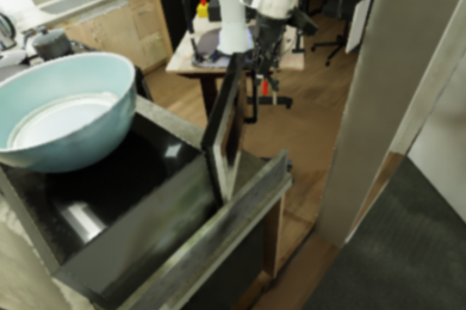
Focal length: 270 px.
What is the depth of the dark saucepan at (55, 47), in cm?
141.2
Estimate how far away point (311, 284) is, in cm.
140.0
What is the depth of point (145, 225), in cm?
48.0
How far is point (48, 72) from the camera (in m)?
0.562
